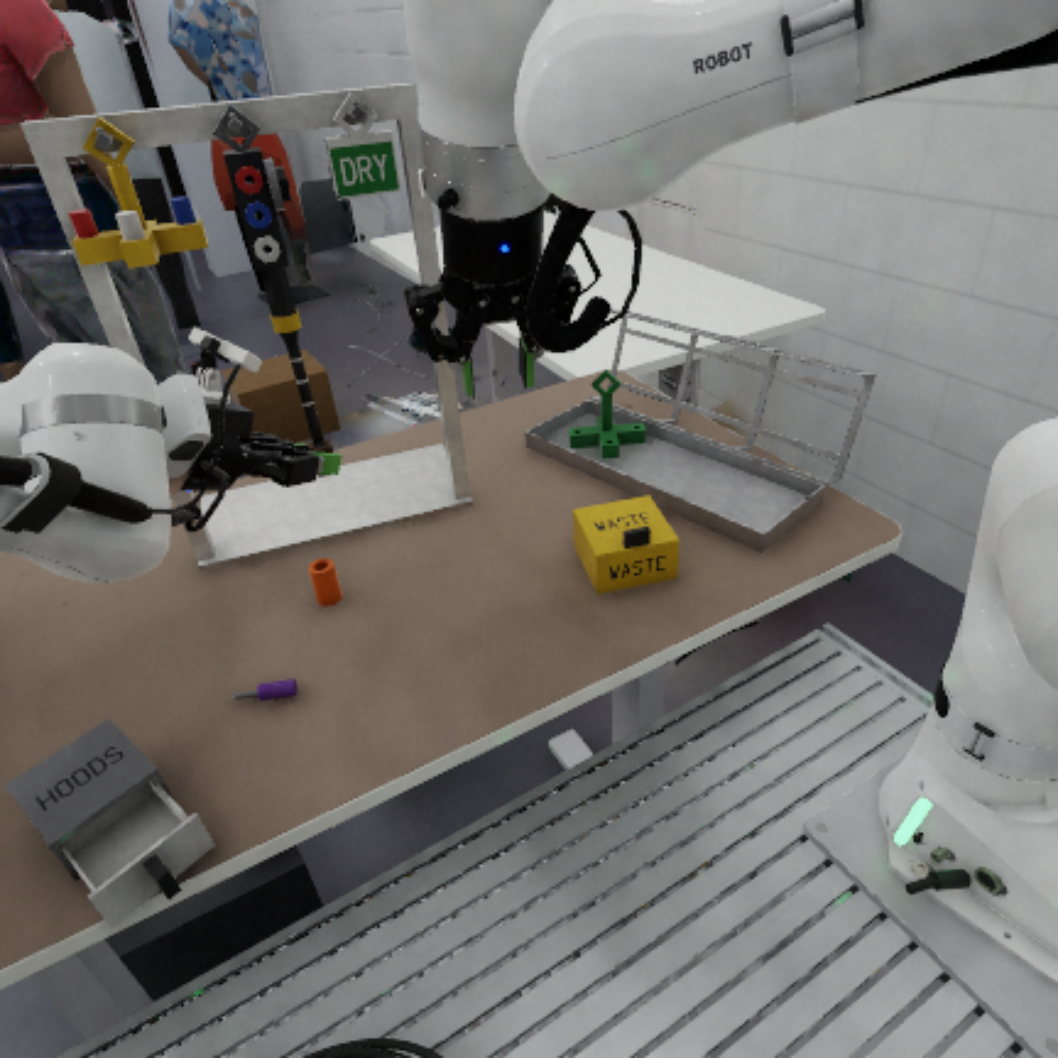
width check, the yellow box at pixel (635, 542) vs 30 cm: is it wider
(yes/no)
no
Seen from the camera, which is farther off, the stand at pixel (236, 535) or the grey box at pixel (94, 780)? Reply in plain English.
I'd go with the stand.
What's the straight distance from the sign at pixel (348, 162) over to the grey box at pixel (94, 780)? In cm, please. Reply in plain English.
The distance is about 57.8 cm.
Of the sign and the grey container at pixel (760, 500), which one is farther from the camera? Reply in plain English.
The grey container is deeper.
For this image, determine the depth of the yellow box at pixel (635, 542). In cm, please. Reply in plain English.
Roughly 78.1 cm from the viewpoint.
